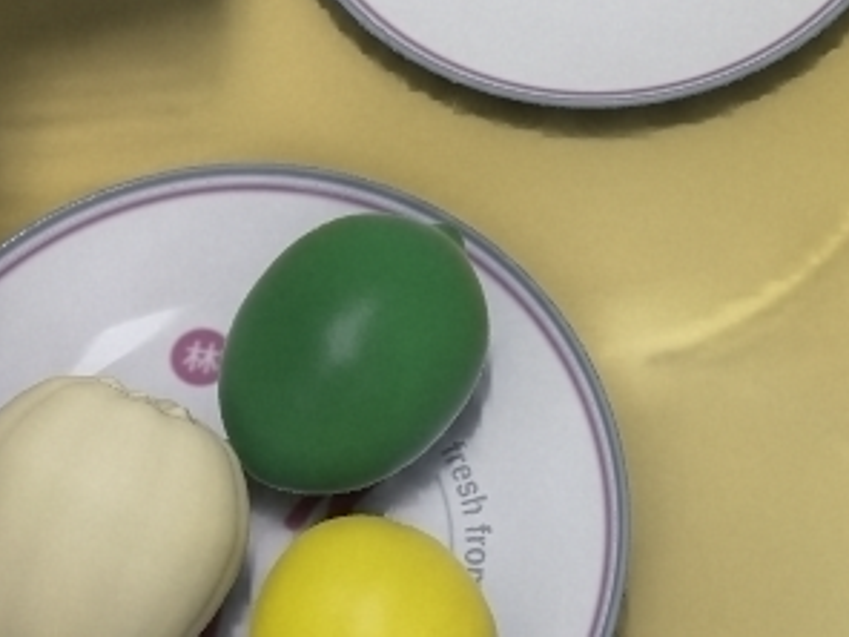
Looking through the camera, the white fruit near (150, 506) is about thirty-seven inches away.
